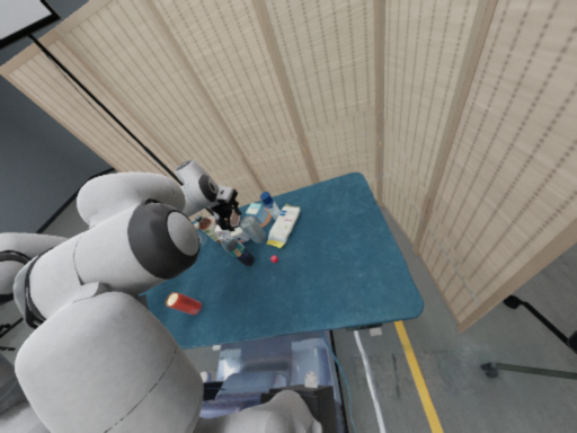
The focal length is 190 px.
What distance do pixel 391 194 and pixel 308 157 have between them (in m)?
0.662

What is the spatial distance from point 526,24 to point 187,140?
1.541 metres

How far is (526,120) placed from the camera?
44.0 centimetres

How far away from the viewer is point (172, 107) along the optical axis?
46.69 inches

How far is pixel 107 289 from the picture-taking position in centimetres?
22.5

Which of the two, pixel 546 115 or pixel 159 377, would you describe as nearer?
pixel 159 377

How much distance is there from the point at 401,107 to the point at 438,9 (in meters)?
0.363

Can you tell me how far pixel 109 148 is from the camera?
4.473ft

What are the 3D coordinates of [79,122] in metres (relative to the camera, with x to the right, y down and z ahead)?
(-1.338, -0.602, 1.227)

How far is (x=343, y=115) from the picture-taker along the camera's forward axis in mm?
1145

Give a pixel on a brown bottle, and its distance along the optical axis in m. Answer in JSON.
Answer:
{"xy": [204, 223], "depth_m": 0.931}

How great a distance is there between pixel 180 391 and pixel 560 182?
30.78 inches

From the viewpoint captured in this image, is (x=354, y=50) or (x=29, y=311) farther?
(x=354, y=50)

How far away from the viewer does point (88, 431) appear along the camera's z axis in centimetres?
16.9

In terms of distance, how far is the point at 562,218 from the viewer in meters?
0.425

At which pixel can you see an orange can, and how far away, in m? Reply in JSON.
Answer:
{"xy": [191, 302], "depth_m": 0.790}

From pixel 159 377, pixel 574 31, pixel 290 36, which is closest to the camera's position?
pixel 159 377

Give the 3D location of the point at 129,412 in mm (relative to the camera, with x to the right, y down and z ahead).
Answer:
(-152, 186, 182)

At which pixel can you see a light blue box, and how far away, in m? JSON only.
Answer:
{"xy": [260, 213], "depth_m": 0.990}

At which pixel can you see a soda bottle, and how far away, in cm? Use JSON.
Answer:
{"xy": [238, 249], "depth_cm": 78.3}

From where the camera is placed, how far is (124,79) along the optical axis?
1.071 m
